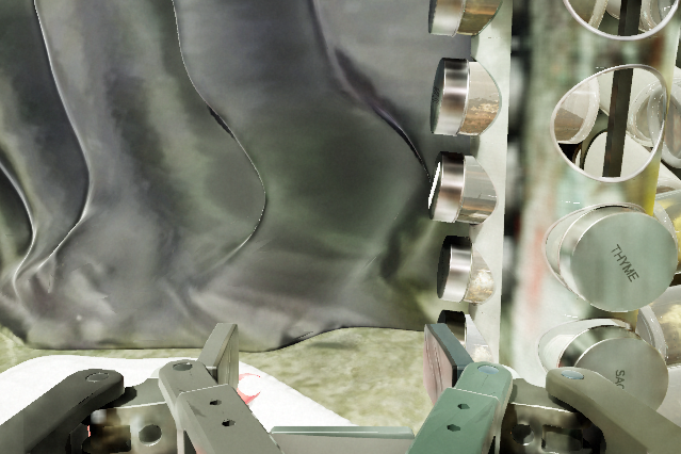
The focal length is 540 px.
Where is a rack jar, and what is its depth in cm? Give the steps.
Location: (463, 284)
Opposite edges: (465, 237), (465, 301)
Size in the image = 301 - 237 = 64 px
Physical size ≈ 4.2 cm
Distance from the camera = focal length * physical size / size in the image = 540 * 4.2 / 64 = 35.4 cm
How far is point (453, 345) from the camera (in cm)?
15.5
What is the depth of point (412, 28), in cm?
49.4
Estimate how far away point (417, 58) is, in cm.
49.9
